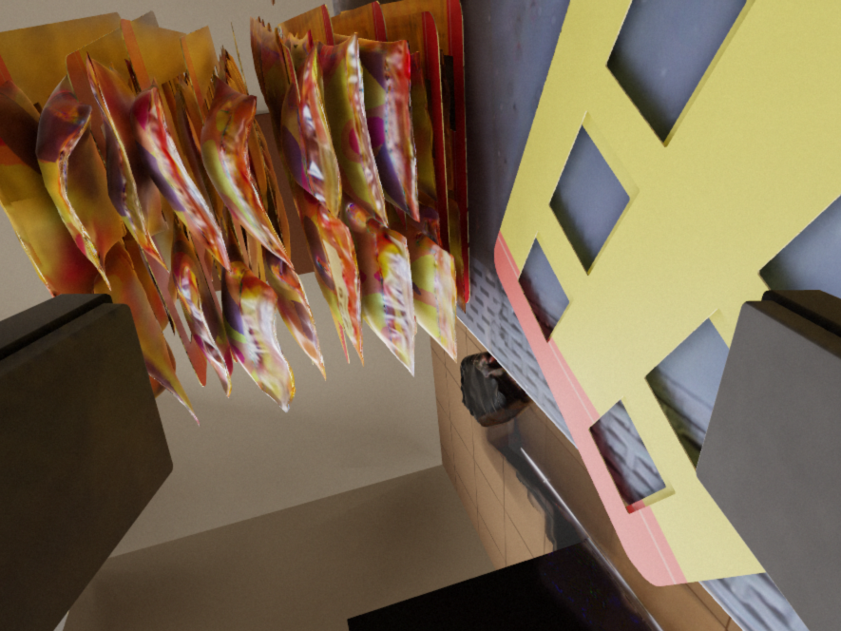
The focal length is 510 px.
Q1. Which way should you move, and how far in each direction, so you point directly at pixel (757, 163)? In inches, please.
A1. 2.7 inches to the right and 1.0 inches up

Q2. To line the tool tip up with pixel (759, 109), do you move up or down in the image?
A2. up

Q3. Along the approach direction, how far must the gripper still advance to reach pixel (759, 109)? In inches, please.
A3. approximately 2.3 inches

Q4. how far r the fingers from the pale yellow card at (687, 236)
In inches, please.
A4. approximately 3.9 inches

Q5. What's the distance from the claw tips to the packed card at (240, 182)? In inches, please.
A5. approximately 7.1 inches

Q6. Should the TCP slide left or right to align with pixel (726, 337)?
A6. right

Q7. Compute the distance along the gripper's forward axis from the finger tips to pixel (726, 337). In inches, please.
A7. approximately 2.4 inches

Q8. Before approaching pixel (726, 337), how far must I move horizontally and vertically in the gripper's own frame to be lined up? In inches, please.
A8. 3.0 inches to the right and 0.6 inches down

